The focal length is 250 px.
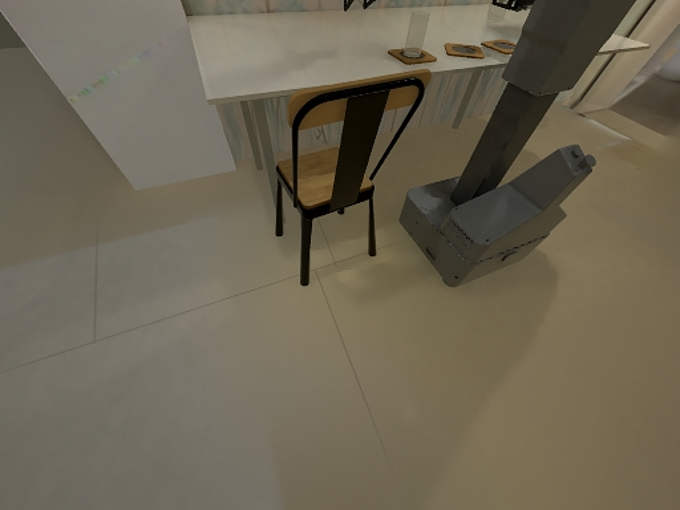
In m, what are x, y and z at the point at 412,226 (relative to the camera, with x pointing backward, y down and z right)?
(-1.308, -0.147, 0.373)

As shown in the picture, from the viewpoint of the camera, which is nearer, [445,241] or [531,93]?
[531,93]

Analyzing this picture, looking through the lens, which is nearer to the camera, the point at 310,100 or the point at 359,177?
the point at 310,100

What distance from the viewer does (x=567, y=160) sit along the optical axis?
78.7 cm

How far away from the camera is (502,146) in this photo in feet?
3.091

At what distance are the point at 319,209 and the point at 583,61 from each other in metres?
0.901

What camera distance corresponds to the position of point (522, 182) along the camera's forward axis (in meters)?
0.929

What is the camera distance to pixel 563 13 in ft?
2.157

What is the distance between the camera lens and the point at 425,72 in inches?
24.44

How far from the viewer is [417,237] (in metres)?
1.292

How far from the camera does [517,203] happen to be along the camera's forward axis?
941 mm

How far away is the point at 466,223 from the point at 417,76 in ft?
1.916

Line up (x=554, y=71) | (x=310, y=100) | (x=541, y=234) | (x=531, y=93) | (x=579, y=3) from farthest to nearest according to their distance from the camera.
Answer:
1. (x=541, y=234)
2. (x=531, y=93)
3. (x=554, y=71)
4. (x=579, y=3)
5. (x=310, y=100)

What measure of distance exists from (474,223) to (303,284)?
0.776 m

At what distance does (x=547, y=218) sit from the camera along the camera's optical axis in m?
0.974

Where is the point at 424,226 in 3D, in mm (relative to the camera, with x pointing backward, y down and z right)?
(-1214, -137, 403)

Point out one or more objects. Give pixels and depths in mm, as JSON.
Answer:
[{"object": "chair", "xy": [308, 185], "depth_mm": 970}, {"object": "wooden coaster", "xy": [423, 56], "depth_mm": 963}]

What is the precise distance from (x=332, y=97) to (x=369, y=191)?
474 millimetres
